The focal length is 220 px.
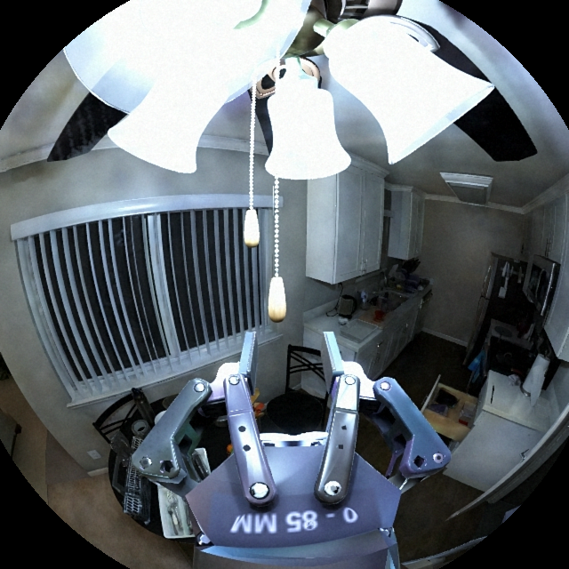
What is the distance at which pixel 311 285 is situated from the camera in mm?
2088

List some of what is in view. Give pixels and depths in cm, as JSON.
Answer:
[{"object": "white cutlery tray", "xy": [164, 497], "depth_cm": 60.1}, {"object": "dark metal water bottle", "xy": [142, 406], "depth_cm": 99.1}, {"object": "grey dishwasher cutlery basket", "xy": [123, 447], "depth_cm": 65.5}]

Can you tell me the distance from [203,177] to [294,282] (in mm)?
1138

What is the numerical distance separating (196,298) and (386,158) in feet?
6.081

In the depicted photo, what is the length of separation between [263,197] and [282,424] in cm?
164.5

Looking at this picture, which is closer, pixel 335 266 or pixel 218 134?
pixel 218 134

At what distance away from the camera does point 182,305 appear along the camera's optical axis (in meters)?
1.461

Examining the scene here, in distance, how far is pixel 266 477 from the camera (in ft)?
0.190

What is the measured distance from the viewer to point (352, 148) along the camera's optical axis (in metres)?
1.371

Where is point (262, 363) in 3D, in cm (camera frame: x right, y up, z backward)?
(-19.6, -70.9, -192.0)

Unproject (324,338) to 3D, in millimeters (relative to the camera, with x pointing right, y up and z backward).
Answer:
(25, -34, -139)

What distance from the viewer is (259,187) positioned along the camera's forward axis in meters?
1.475

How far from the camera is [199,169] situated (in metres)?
1.169

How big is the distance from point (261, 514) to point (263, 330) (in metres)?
1.874

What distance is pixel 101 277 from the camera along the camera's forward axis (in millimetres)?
1042

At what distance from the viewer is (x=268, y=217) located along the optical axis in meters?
1.715

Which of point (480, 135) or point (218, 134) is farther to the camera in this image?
point (218, 134)

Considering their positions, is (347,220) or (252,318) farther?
(252,318)
